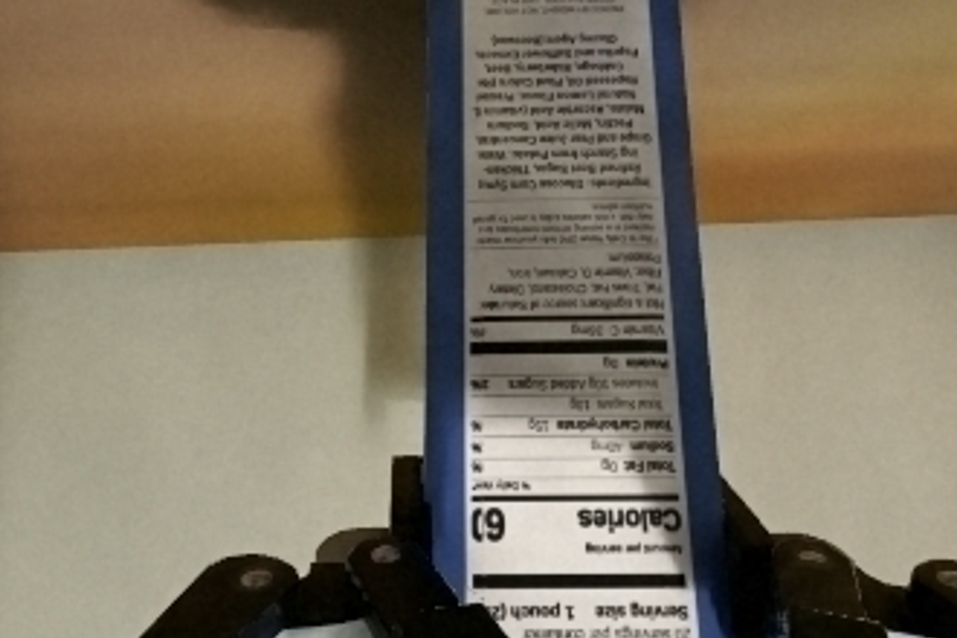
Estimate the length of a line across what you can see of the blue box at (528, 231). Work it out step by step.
True span ≈ 5.1 cm
Edges: (426, 241), (698, 217)
Apparent span = √((698 − 426)² + (241 − 217)²) = 273 px
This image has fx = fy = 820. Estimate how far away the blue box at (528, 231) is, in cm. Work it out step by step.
Depth = focal length × true span ÷ apparent span = 820 × 5.1 ÷ 273 = 15.3 cm
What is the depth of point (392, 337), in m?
0.423
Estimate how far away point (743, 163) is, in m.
0.374
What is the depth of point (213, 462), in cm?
40.7
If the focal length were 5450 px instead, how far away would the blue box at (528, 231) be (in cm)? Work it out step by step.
Depth = focal length × true span ÷ apparent span = 5450 × 5.1 ÷ 273 = 101.8 cm
